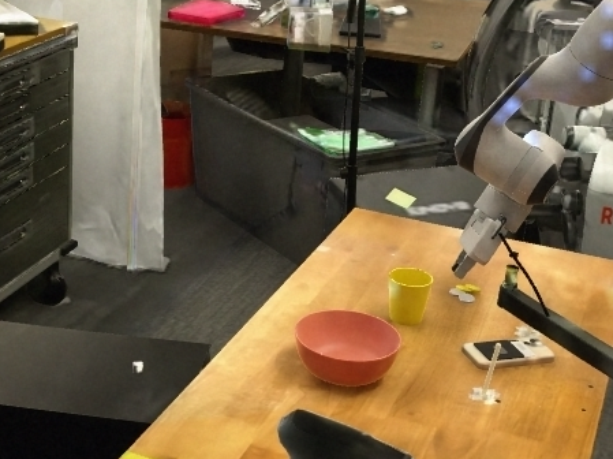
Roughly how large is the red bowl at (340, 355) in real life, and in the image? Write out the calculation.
Actual span ≈ 16.9 cm
Edge pixels: (296, 348), (399, 348)
Span in the image = 399 − 296 = 103 px
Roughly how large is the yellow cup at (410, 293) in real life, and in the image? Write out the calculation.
Actual span ≈ 10.6 cm
Edge pixels: (410, 267), (410, 326)
Span in the image = 326 − 267 = 59 px
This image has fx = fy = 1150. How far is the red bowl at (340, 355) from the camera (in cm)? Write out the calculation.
Depth = focal length × actual span ÷ span in the image = 1150 × 16.9 ÷ 103 = 188.7 cm
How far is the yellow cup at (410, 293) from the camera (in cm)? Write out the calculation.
Depth = focal length × actual span ÷ span in the image = 1150 × 10.6 ÷ 59 = 206.6 cm
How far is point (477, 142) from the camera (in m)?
1.966
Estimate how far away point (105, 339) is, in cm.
241.8
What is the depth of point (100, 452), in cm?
216.8
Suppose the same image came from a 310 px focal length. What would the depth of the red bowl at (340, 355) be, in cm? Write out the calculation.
Depth = focal length × actual span ÷ span in the image = 310 × 16.9 ÷ 103 = 50.9 cm
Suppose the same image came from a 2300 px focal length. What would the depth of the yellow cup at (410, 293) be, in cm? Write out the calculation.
Depth = focal length × actual span ÷ span in the image = 2300 × 10.6 ÷ 59 = 413.2 cm
